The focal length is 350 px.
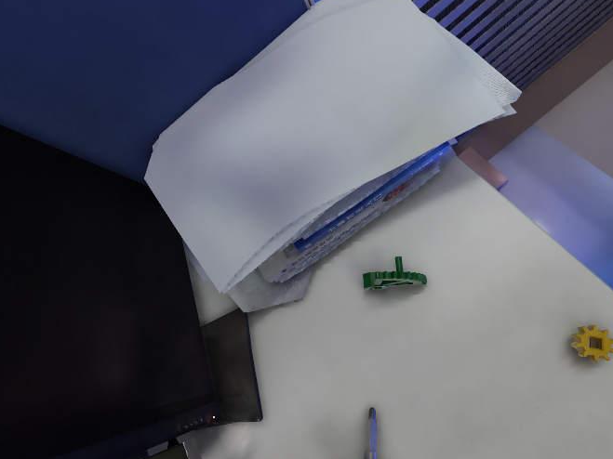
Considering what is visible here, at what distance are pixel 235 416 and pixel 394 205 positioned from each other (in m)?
0.352

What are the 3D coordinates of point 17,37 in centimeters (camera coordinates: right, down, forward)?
(-27.8, -18.5, 33.5)

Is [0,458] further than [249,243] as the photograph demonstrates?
No

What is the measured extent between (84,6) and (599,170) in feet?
4.287

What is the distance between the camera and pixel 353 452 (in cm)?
42.4

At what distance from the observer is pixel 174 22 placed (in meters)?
0.400

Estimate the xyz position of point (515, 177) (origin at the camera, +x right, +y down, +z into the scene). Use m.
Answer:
(0.674, -0.168, 1.129)

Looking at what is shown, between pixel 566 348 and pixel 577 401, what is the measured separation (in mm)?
50

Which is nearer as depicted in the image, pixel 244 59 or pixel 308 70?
pixel 308 70

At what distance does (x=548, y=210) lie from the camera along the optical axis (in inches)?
42.17

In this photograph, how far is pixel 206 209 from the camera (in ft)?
1.434

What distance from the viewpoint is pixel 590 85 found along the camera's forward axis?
112.2cm

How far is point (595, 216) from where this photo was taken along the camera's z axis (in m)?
1.022

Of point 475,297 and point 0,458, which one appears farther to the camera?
point 475,297

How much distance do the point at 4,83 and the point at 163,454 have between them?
39.5 cm

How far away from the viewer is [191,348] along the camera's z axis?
466 millimetres

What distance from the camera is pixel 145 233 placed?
1.591 ft

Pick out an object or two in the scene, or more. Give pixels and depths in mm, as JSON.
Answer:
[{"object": "blue book", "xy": [391, 184], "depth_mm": 424}, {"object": "pinion", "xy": [579, 339], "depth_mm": 349}, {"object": "papers", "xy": [363, 107], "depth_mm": 409}, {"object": "quadrant", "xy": [406, 279], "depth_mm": 401}]
